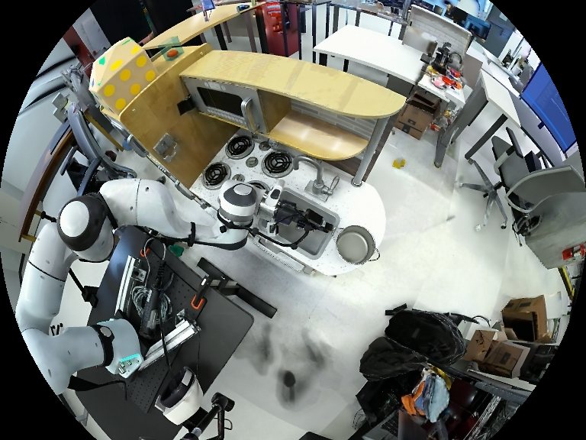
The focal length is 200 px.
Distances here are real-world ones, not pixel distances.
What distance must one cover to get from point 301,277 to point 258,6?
1.965m

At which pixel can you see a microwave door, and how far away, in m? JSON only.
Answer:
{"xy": [225, 106], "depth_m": 0.524}

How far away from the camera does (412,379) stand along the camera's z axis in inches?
26.08

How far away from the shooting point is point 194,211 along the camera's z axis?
4.525 feet

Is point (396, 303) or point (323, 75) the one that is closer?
point (323, 75)

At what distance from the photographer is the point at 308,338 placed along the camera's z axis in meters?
1.078

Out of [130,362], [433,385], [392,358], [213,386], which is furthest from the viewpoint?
[213,386]

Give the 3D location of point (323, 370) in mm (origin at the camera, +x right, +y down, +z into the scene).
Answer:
(185, 922, 1003)

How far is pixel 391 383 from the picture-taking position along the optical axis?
0.775 meters

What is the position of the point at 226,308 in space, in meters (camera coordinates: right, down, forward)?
(-0.182, 0.245, 0.502)

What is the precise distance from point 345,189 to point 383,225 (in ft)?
0.644

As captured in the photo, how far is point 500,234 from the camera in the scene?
1160 mm

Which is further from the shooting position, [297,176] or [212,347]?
[297,176]

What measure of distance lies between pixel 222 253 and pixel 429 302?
1.439m

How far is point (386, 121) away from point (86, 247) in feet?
2.303

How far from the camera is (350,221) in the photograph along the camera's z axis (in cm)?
70.5

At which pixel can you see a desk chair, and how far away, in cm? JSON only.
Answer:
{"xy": [508, 172], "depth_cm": 80.6}

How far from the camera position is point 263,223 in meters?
0.733

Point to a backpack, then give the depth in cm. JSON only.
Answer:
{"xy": [421, 328], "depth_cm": 83.1}

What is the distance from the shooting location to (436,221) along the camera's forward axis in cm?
124.9

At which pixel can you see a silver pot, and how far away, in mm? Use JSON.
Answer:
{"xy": [356, 237], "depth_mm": 683}
